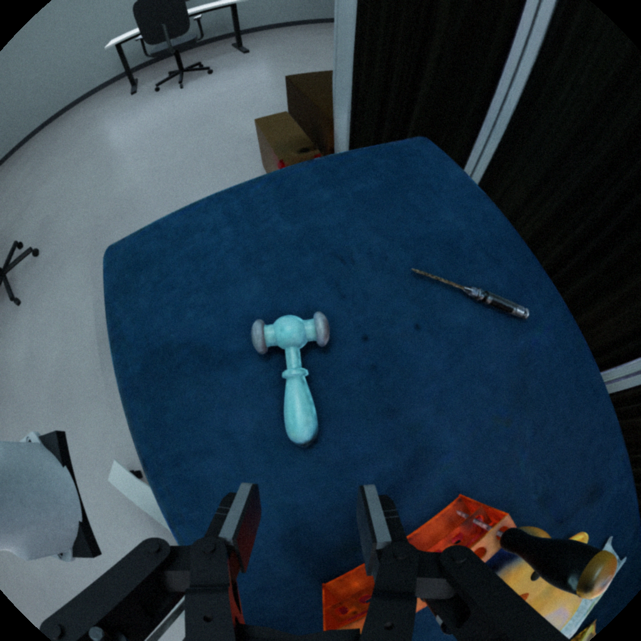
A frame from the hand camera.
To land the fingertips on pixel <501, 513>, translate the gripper 15.2 cm right, 7.9 cm down and 4.7 cm forward.
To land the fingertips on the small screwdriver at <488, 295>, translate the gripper 20.8 cm right, 9.1 cm up and 20.8 cm forward.
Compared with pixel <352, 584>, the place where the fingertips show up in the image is higher.
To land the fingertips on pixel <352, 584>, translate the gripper 3.8 cm right, 19.5 cm down and 7.8 cm forward.
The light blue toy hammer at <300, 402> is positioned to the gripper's left.
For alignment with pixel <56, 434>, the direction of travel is left.
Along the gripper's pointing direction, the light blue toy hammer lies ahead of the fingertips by 14.3 cm.
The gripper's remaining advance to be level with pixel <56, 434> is 12.3 cm.
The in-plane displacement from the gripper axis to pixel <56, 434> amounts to 33.4 cm left and 7.7 cm down.
